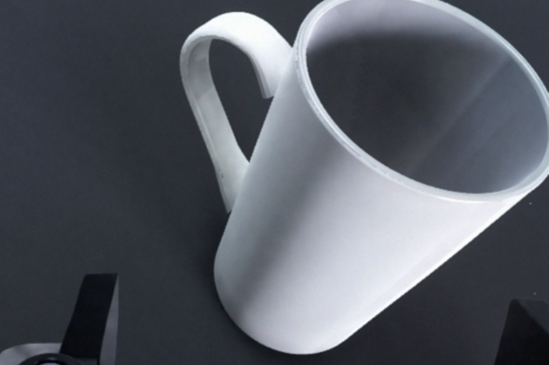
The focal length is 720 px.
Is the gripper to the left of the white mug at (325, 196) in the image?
Yes

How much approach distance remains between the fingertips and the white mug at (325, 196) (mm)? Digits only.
46

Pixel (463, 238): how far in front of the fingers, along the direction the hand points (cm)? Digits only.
5

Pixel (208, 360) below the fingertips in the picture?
Yes

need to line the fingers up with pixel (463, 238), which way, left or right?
right

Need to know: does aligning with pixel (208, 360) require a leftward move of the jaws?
Yes

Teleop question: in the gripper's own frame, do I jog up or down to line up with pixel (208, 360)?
down

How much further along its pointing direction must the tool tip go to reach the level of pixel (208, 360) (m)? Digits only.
0.10

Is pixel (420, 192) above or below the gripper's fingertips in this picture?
Above

